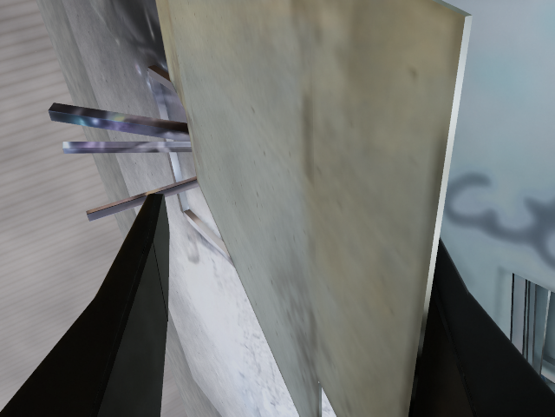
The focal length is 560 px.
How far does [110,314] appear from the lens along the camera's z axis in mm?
93

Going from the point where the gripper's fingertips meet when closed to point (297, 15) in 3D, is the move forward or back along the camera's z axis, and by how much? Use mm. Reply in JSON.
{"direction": "back", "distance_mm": 21}

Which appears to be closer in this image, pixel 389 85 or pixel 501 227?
pixel 389 85

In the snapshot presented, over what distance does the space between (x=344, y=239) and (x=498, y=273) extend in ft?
0.250

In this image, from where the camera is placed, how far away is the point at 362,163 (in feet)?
0.309

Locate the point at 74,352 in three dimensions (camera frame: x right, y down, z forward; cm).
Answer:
(-3.2, 2.2, 8.8)

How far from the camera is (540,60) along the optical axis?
5.07 inches

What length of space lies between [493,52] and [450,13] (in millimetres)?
86

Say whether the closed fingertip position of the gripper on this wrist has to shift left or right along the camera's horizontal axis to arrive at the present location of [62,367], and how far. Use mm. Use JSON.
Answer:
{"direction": "left", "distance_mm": 34}

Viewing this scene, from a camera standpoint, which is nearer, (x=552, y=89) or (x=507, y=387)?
(x=507, y=387)

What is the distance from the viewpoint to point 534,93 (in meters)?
0.133

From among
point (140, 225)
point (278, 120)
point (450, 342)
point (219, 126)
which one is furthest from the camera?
point (219, 126)

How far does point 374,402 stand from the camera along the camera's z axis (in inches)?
4.72

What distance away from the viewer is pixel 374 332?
109 millimetres

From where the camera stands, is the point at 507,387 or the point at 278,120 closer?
the point at 507,387

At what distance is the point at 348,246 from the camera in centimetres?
11.1

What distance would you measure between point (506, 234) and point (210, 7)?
0.370 ft

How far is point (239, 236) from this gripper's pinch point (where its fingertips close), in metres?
0.109

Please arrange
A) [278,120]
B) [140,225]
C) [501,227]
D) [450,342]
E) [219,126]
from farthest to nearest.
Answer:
[219,126] > [501,227] > [278,120] > [140,225] > [450,342]

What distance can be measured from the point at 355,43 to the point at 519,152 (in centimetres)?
7.7

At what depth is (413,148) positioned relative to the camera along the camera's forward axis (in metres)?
0.077

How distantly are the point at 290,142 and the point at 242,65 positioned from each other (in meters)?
0.038

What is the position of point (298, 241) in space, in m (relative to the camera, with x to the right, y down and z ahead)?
(0.005, 0.008, 0.146)

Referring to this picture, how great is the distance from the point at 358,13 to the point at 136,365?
0.069 meters

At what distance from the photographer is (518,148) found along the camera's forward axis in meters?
0.143

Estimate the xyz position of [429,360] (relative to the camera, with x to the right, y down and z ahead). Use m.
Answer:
(0.027, 0.027, 0.100)

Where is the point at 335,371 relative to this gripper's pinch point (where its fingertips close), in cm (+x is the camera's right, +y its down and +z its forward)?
(1.3, 3.5, 1.7)
